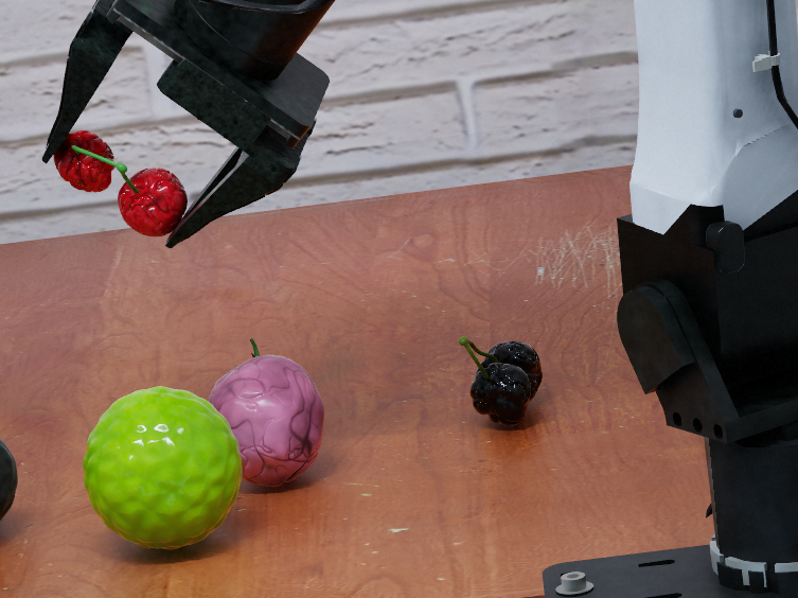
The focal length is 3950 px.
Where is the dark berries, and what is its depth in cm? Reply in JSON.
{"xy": [499, 390], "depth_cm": 184.1}
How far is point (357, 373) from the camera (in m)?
1.976
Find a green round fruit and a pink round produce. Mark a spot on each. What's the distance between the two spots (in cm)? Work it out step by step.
Green round fruit: pixel (164, 474), depth ~ 171.2 cm
Pink round produce: pixel (270, 452), depth ~ 179.4 cm
Offset across the image ~ 4.7 cm
Depth offset = 179.4 - 171.2 = 8.2 cm
Distance = sqrt(offset across the image**2 + depth offset**2) = sqrt(4.7**2 + 8.2**2) = 9.5 cm
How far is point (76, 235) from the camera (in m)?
2.328
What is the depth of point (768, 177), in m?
1.489
